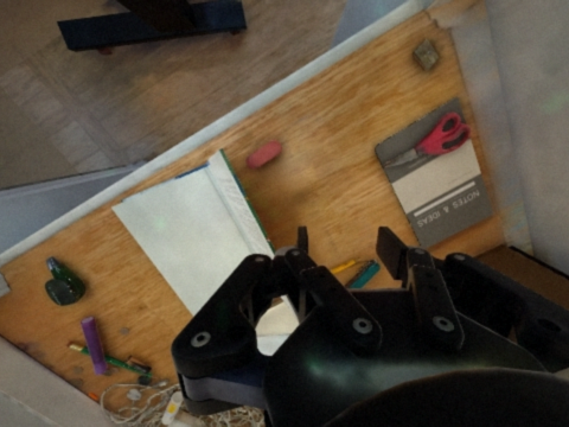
Input: Give the depth of the purple marker @ (93, 346) relative to the camera.
[A] 45.6 cm
[B] 83.4 cm
Output: A
Input: Between the red-handled scissors @ (432, 138) and the green correction tape @ (64, 285), which is at greater depth?
[A] the red-handled scissors
[B] the green correction tape
Output: B
Input: Say the depth of the surface at (415, 138).
[A] 30.7 cm
[B] 17.7 cm
Output: A
